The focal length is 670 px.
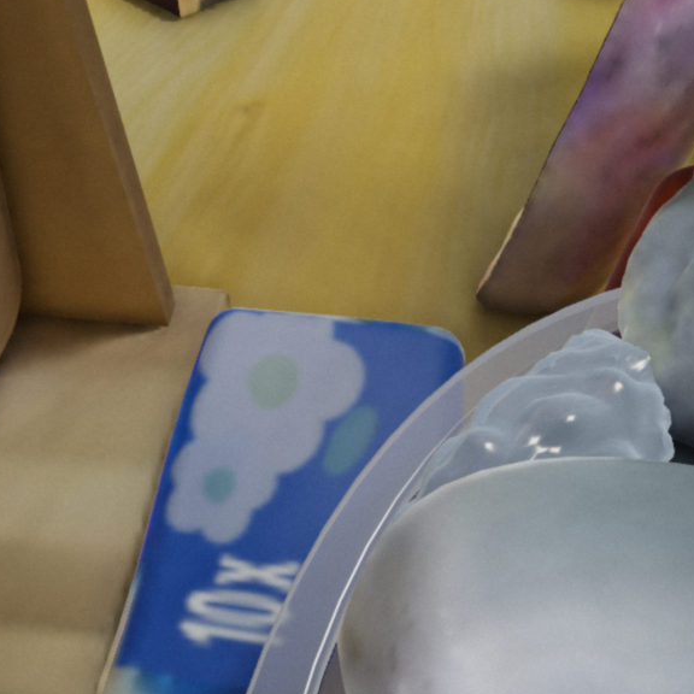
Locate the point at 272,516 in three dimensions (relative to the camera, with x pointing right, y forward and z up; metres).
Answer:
(-0.015, 0.134, -0.034)

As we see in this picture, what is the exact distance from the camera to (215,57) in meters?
0.327

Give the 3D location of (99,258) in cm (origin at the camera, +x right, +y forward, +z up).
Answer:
(-6.7, 18.0, 2.4)

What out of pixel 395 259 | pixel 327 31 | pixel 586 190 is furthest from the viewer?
pixel 327 31

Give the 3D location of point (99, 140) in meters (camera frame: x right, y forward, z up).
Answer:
(-0.056, 0.152, 0.047)

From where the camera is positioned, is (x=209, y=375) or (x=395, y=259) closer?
(x=209, y=375)

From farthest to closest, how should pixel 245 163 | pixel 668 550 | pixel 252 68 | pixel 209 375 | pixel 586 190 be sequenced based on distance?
pixel 252 68 → pixel 245 163 → pixel 586 190 → pixel 209 375 → pixel 668 550

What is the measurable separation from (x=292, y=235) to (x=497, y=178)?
3.53 inches

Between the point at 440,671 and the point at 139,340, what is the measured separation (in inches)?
6.03

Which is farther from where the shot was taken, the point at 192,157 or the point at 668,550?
the point at 192,157

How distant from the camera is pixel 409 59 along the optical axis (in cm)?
33.4

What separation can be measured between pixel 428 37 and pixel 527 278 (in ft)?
0.646

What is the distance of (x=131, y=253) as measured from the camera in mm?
178

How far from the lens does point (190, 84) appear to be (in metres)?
0.309

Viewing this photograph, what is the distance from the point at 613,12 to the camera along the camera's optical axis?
0.380 m

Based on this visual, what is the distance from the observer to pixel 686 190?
0.121 m

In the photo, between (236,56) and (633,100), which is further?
(236,56)

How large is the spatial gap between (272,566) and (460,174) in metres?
0.194

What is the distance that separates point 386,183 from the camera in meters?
0.267

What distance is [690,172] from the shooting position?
0.170 meters

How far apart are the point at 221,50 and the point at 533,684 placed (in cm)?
33.2

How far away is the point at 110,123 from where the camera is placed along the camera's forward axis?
0.502 feet
